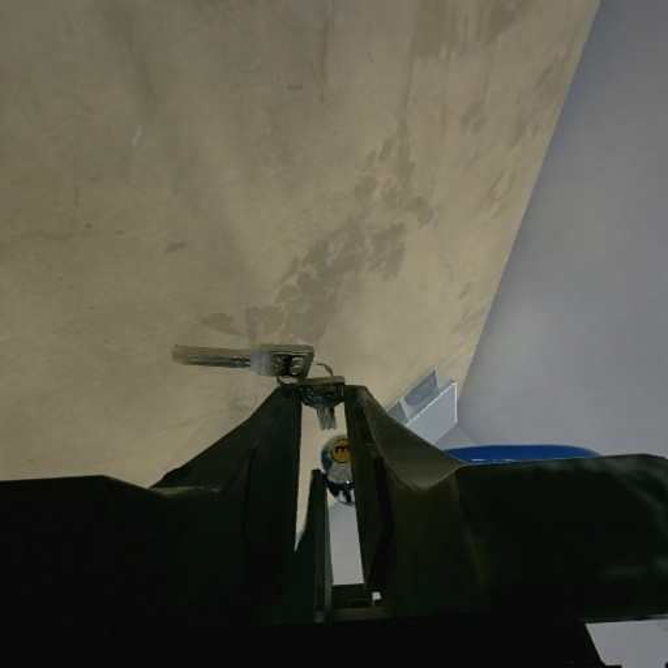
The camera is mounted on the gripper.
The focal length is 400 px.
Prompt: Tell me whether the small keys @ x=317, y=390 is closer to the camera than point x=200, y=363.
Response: No.

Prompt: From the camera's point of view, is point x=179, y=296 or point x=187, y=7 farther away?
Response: Point x=179, y=296.

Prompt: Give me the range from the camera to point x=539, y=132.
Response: 0.332m.

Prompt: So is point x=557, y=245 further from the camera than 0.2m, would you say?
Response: Yes.

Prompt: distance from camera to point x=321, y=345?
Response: 0.339m.

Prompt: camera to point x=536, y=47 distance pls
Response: 0.263m.

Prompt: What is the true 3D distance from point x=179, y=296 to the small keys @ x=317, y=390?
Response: 0.114m.

